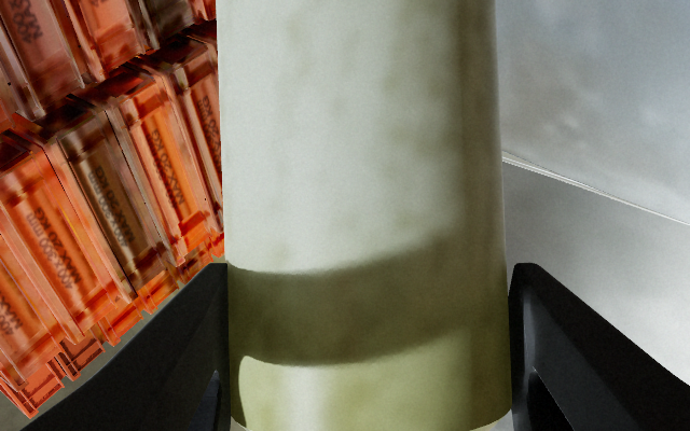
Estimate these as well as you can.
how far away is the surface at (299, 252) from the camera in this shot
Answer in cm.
~9 cm
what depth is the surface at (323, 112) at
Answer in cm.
~8 cm
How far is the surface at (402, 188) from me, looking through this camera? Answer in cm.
~8 cm
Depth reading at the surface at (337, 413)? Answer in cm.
~8 cm
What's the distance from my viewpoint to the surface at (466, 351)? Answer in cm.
~9 cm
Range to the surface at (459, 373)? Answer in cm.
~9 cm
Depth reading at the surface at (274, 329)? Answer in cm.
~9 cm
